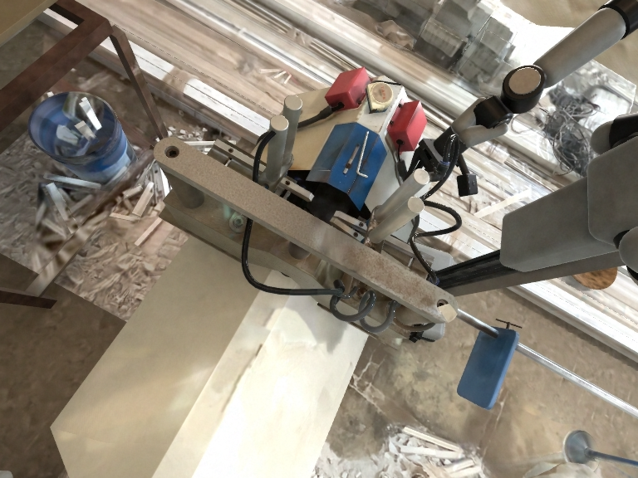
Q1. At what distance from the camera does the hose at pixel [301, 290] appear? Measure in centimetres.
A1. 41.3cm.

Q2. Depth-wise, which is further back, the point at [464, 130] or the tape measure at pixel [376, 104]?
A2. The tape measure at pixel [376, 104].

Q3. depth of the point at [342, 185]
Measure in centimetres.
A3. 70.5cm.

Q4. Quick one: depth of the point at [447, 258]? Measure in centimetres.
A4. 170.0cm.

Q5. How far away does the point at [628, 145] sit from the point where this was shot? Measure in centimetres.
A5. 60.8cm.

